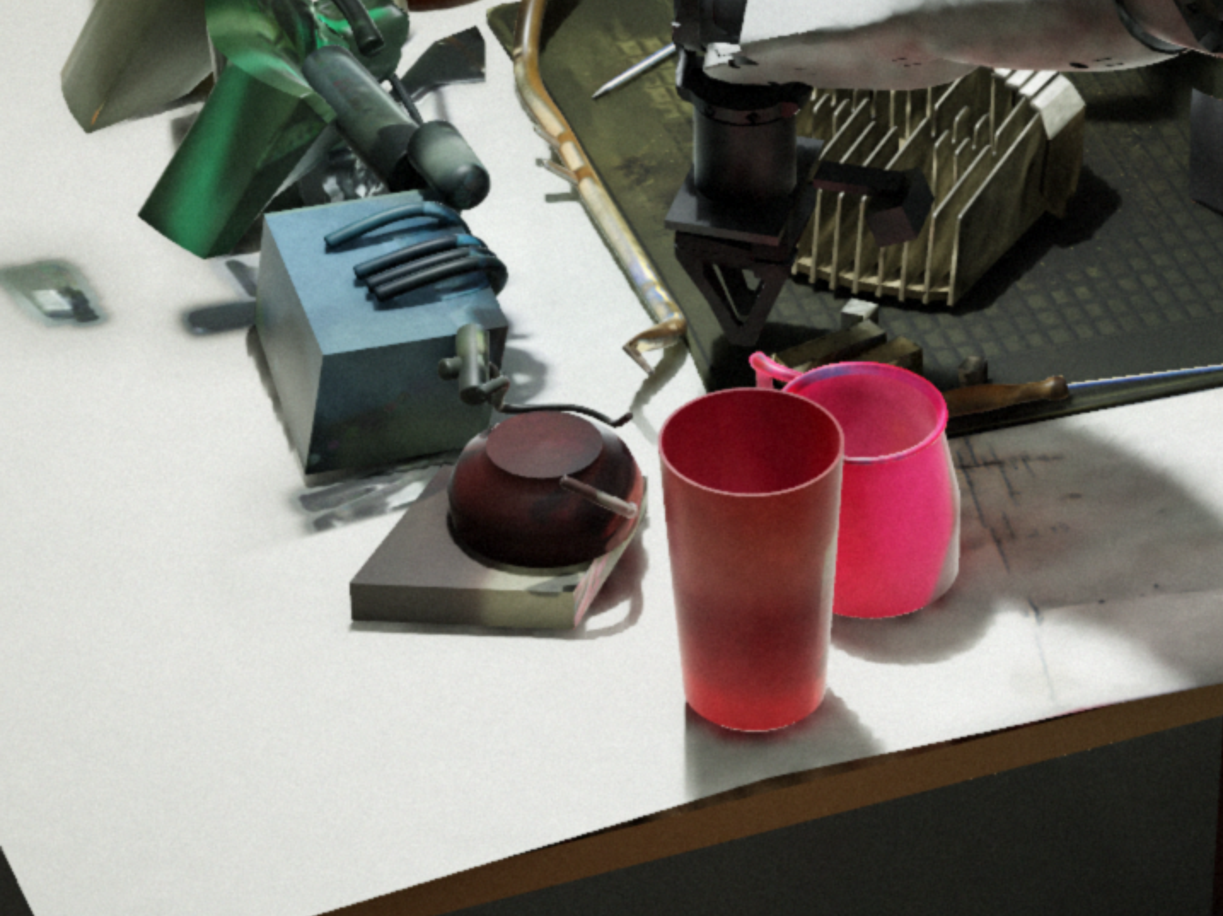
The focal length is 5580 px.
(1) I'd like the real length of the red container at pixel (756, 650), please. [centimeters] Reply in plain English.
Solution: My estimate is 18 cm.
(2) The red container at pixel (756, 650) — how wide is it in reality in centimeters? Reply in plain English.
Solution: I'd put it at 9 cm.
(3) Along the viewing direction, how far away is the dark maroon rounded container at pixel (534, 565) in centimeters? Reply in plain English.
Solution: It's about 301 cm away.
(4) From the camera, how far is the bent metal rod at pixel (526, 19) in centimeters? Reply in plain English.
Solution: 344 cm, roughly.
